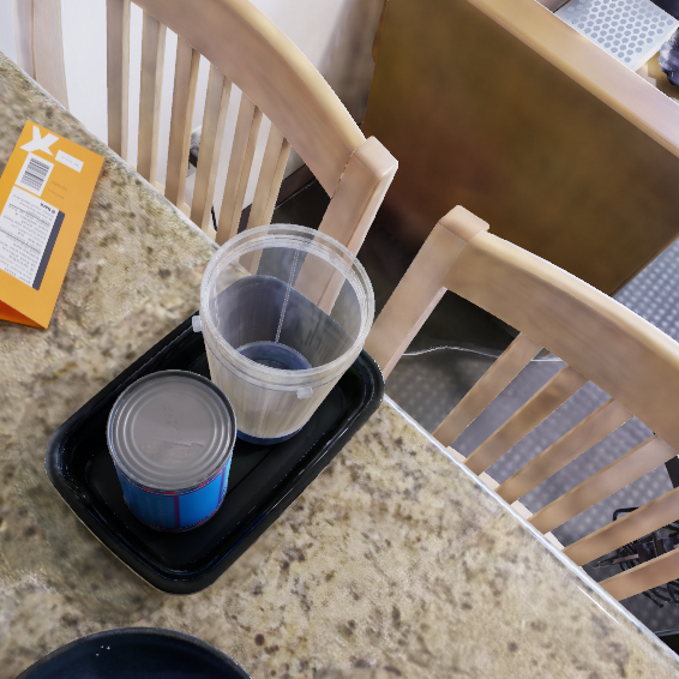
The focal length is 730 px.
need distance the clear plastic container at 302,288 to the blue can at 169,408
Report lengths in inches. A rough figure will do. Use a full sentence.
Measured point to point, the clear plastic container at 302,288 and the blue can at 169,408 are 5 inches apart.
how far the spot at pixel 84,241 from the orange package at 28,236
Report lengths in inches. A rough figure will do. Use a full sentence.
The 3D distance between the spot at pixel 84,241 and the orange package at 28,236 comes to 2 inches.
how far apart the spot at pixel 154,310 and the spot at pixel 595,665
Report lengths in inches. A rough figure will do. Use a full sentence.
distance from the spot at pixel 154,310 to the spot at pixel 595,665 is roughly 16 inches
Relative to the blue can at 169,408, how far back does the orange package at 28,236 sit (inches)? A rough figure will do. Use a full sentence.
Depth-wise, the orange package at 28,236 exceeds the blue can at 169,408 by 5 inches.
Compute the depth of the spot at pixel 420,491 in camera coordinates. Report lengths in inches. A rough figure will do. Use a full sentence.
Relative to the camera, the spot at pixel 420,491 sits at a depth of 22 inches.
